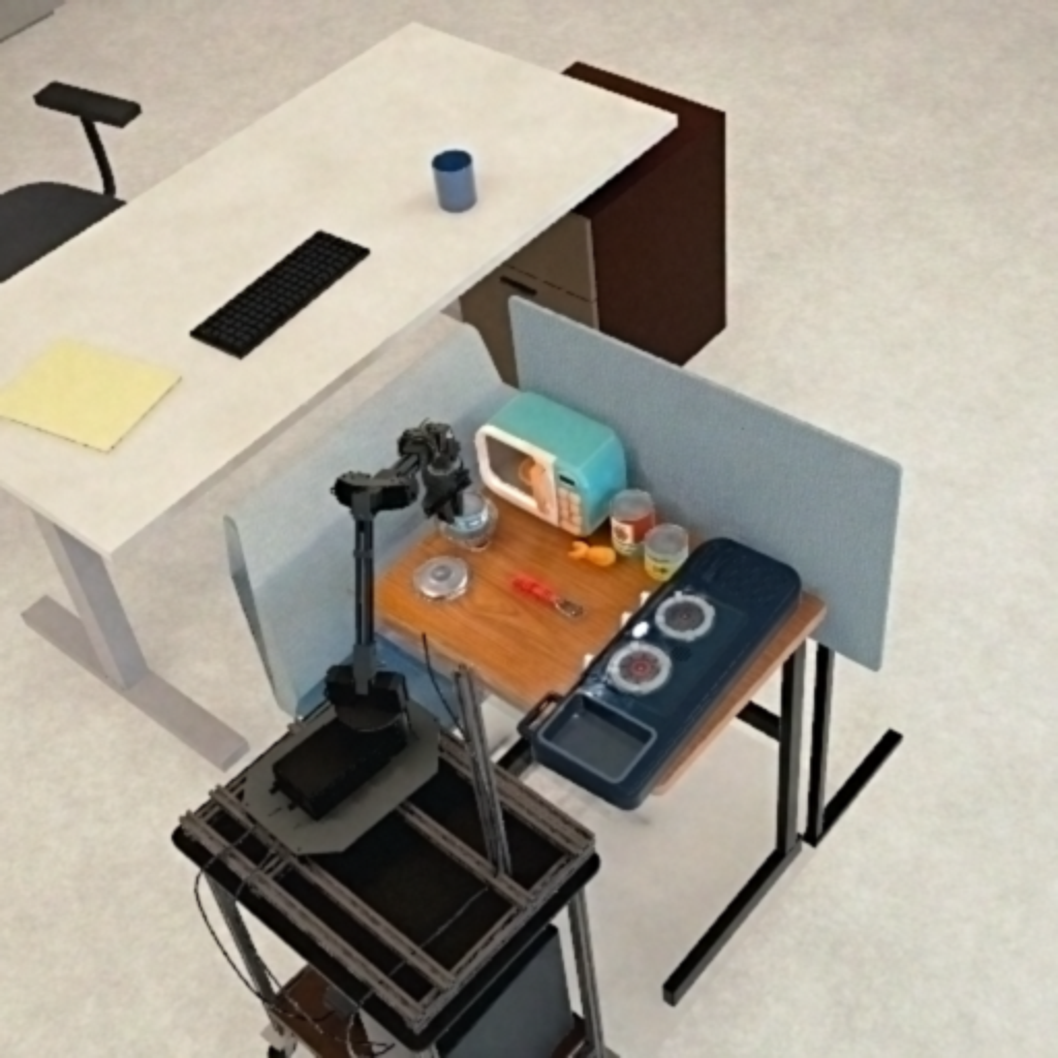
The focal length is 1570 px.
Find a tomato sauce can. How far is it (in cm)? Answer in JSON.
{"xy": [623, 507], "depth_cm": 238.6}
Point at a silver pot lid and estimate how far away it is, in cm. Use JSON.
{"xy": [455, 571], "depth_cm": 241.3}
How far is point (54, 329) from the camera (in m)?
2.907
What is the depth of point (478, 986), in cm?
197.5
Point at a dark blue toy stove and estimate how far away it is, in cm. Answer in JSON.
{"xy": [589, 744], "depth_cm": 216.6}
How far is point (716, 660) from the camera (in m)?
2.207
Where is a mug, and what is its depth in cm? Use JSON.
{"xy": [447, 178], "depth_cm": 298.4}
